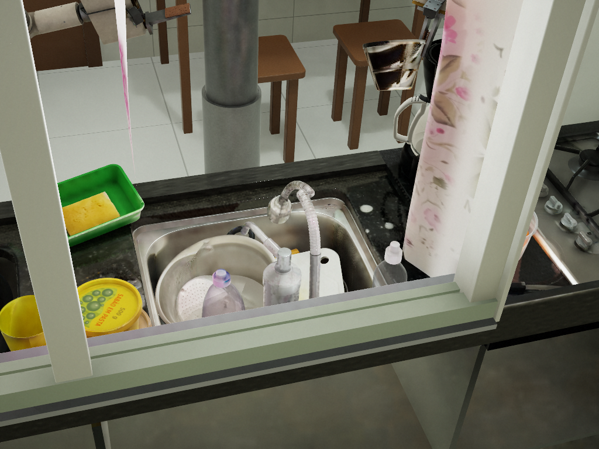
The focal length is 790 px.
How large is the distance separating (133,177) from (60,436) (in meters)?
1.612

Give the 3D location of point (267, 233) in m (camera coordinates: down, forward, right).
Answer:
(0.021, 1.861, -0.075)

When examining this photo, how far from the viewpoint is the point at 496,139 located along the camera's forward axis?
109.2 centimetres

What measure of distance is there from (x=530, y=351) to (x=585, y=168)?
52.6cm

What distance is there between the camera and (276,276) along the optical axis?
131.1 centimetres

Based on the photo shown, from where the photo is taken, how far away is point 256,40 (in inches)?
77.35

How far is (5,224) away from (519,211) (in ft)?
3.600

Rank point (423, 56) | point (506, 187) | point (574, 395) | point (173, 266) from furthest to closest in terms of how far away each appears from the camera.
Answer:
point (574, 395), point (173, 266), point (423, 56), point (506, 187)

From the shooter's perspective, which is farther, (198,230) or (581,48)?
(198,230)

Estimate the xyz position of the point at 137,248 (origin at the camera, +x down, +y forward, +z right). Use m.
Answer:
(0.051, 1.719, -0.351)

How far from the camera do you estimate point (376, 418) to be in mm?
1931

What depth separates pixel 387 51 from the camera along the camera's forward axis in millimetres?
1509

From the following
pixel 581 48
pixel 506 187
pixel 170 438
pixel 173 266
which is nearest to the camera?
pixel 581 48

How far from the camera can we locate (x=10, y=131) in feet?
2.704

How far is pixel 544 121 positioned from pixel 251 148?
119.5 cm

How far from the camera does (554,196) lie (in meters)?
1.827

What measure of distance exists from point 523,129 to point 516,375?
1.170 metres

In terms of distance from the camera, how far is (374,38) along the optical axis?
335.5 centimetres

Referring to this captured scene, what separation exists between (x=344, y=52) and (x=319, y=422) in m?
1.981

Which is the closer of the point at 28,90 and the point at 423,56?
the point at 28,90

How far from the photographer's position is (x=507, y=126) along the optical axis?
1.058m

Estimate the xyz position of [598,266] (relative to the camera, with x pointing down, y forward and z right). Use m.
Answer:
(0.088, 1.654, 0.621)

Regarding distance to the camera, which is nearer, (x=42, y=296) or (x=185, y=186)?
(x=42, y=296)
